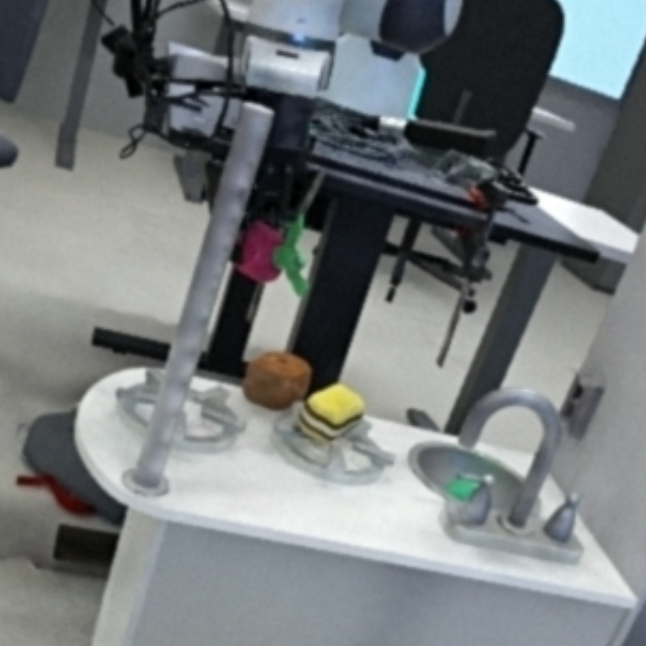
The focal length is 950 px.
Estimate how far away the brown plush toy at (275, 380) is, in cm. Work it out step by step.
Physical span: about 7.4 cm
Edges: (246, 372), (307, 390)
Apparent span = sqrt((307 - 246)^2 + (390 - 372)^2) = 64 px
Distance from the camera = focal length * physical span / apparent span = 950 * 7.4 / 64 = 109.8 cm
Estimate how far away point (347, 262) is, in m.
1.32
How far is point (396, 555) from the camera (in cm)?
91.2
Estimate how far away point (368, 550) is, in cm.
90.5
